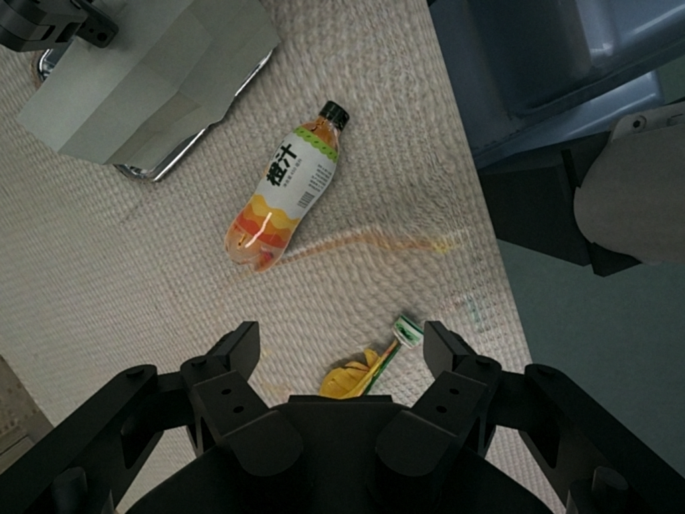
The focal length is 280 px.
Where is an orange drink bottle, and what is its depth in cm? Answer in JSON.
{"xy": [283, 207], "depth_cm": 30.1}
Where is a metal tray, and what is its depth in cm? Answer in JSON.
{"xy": [146, 179], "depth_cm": 34.7}
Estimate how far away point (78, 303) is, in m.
0.407
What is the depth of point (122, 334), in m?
0.416
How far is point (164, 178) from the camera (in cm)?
36.1
